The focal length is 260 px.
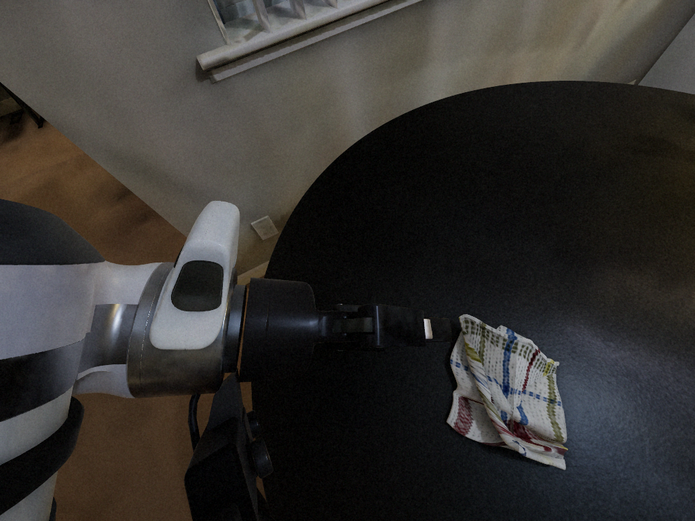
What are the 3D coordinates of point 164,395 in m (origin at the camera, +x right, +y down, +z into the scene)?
(-0.112, 0.082, 0.161)

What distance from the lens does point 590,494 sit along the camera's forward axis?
0.911 ft

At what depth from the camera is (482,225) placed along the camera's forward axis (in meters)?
0.446

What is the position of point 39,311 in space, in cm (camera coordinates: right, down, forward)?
(-10.0, 1.7, 8.6)

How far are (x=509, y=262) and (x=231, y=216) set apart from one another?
0.409 meters

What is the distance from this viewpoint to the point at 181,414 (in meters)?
1.063

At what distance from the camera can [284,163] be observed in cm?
88.2

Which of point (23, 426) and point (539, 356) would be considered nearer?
point (23, 426)

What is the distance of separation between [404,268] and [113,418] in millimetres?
1403

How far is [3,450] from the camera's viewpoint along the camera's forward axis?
0.079 m

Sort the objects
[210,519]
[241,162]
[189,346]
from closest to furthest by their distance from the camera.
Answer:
[210,519], [189,346], [241,162]

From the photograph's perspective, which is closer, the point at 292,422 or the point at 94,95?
the point at 292,422

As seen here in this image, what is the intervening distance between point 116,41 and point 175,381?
0.695 metres

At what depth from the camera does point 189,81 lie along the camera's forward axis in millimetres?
601

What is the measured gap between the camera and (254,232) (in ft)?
3.496

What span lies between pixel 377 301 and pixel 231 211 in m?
0.283

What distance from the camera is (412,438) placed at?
1.043 feet

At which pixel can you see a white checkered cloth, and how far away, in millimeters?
(514, 382), 304 millimeters
